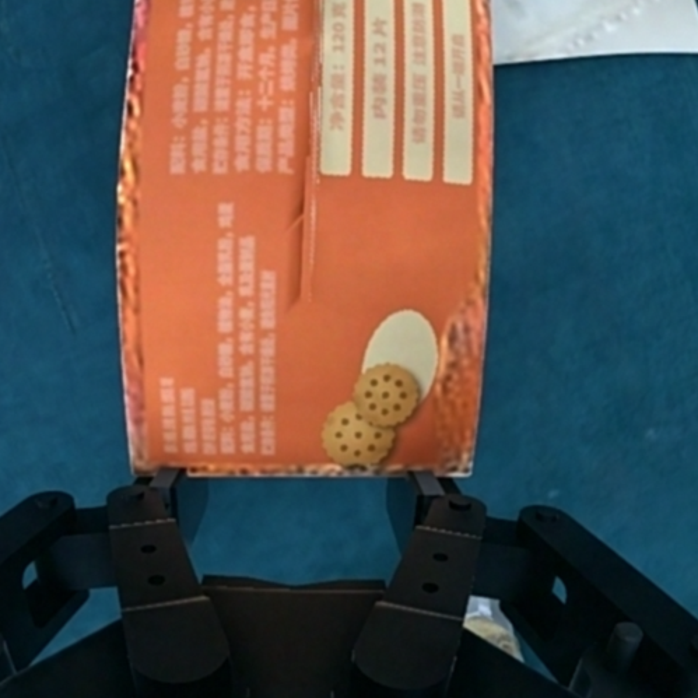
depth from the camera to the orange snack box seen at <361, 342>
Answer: 4.8 in
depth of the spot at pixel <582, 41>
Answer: 7.8 in
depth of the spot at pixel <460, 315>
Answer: 4.9 in
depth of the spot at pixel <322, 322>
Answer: 4.8 in
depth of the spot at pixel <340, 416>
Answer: 5.0 in
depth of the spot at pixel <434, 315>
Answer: 4.9 in
